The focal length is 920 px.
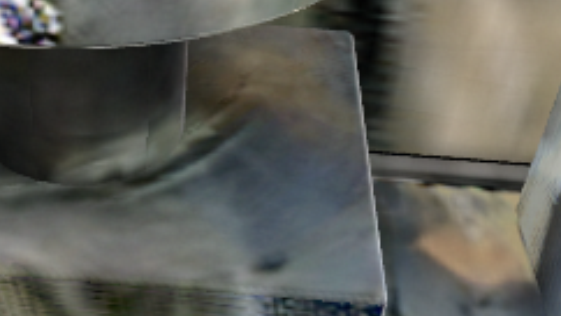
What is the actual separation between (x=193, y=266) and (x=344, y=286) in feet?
0.057

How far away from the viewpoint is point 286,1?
83 millimetres

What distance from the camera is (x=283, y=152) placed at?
125 millimetres

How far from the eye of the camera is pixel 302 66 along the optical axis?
0.142 metres

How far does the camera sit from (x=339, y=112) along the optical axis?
134 millimetres

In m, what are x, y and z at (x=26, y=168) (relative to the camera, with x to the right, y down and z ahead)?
(-0.032, 0.001, 0.114)

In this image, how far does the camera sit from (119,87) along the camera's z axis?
108 mm

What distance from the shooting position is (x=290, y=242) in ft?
0.364

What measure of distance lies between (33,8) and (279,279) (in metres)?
0.046

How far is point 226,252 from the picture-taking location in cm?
10.8

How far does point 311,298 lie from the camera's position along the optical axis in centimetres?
10.5

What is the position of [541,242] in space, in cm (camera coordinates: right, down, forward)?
(4.5, 1.5, 16.4)

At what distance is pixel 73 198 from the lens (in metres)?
0.113

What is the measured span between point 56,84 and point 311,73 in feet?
0.155

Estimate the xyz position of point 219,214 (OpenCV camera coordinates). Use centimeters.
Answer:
(-0.8, 0.7, 11.3)
